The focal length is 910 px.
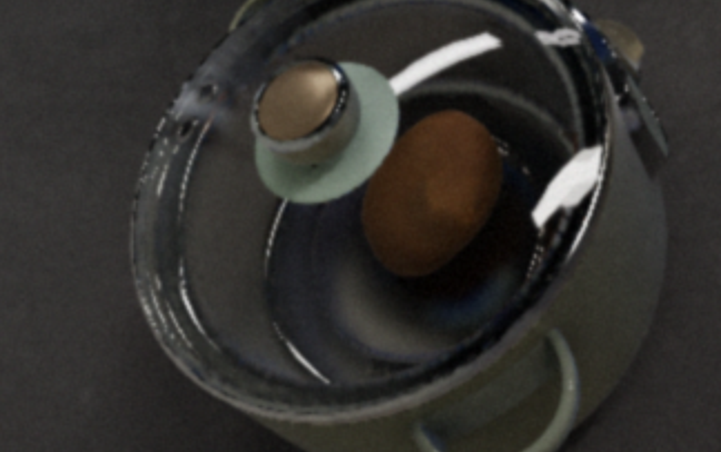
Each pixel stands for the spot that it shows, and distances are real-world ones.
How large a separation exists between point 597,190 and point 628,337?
92mm

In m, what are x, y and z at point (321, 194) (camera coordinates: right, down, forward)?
(-0.016, -0.013, 0.381)

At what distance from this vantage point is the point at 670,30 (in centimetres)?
53.1

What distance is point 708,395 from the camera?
1.449ft

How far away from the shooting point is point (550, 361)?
37.1 centimetres

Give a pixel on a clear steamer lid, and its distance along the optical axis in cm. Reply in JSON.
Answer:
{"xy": [412, 139], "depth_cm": 37.7}

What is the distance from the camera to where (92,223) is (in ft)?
2.206

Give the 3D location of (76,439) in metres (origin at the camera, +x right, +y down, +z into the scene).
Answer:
(-0.180, 0.135, 0.595)

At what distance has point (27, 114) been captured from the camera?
29.98 inches

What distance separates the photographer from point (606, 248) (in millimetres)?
369

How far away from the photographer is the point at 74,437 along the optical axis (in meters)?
0.597

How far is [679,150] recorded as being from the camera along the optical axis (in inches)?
19.60
